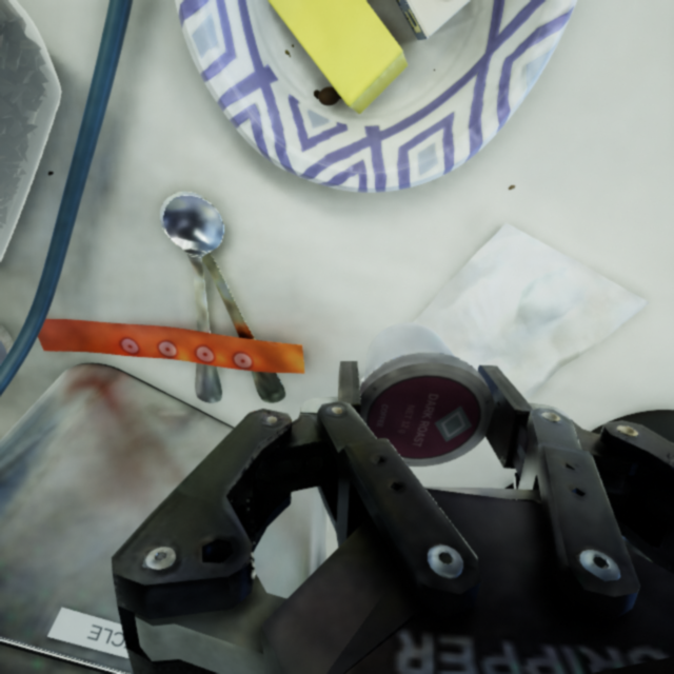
Depth-wise, which is further back, the blue cable at pixel (115, 38) or the metal spoon at pixel (186, 220)?
(a) the blue cable (b) the metal spoon
b
Depth-wise, which is further back, the yellow block at pixel (355, 63) or the spot at pixel (539, 176)?
(a) the spot at pixel (539, 176) (b) the yellow block at pixel (355, 63)
a
Depth-wise, which is further back, the spot at pixel (514, 61) or the spot at pixel (506, 261)?
(a) the spot at pixel (514, 61) (b) the spot at pixel (506, 261)
b
